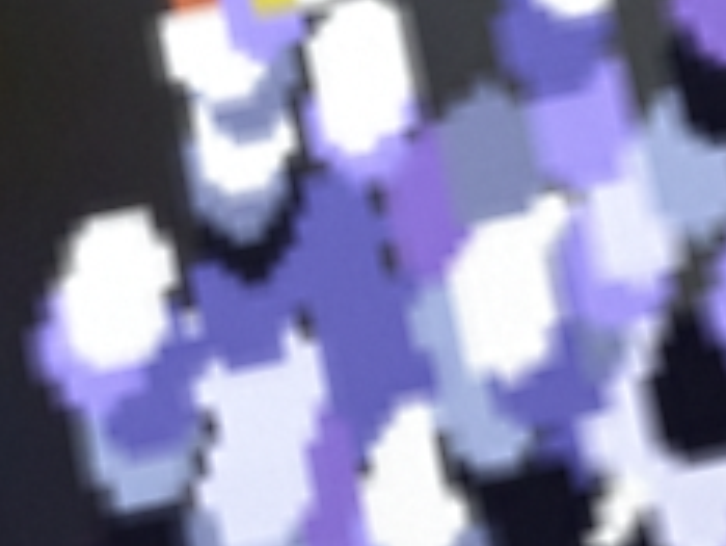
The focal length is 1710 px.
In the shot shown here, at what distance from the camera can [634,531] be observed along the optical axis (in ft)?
0.271

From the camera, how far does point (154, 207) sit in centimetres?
8.6

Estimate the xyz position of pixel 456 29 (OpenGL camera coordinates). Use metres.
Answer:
(0.005, 0.012, -0.087)

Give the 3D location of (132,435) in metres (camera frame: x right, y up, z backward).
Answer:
(-0.011, -0.008, -0.084)

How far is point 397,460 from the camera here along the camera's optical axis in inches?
3.29

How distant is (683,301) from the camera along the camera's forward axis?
8.4 cm

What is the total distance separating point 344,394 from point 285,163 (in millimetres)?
12

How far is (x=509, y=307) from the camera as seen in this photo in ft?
0.277

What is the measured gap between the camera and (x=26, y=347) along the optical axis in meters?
0.085

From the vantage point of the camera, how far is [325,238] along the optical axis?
0.085 meters

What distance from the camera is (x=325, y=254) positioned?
8.5 cm

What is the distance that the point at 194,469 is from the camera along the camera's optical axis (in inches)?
3.31

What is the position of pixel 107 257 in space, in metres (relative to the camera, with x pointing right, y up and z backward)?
(-0.013, 0.001, -0.086)
